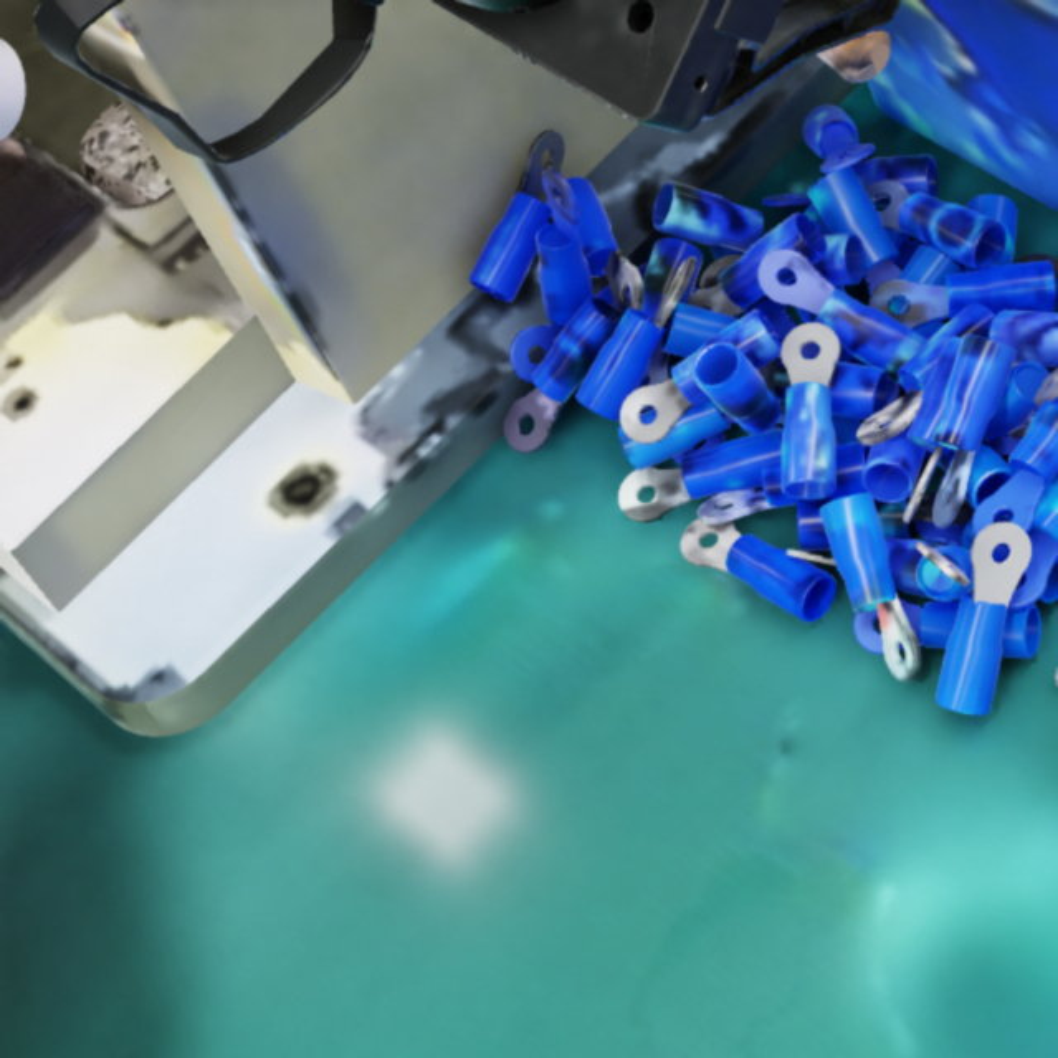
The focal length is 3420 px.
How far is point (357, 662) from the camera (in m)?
0.818
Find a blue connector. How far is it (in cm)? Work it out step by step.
Position in the image: (509, 233)
Endpoints: (489, 294), (562, 138)
Apparent size = √((562 - 489)² + (294 - 138)²) = 172 px
True size ≈ 4.2 cm
Depth = focal length × true size / apparent size = 3420 × 4.2 / 172 = 83.5 cm
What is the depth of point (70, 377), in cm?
83.6
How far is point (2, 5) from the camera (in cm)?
94.3
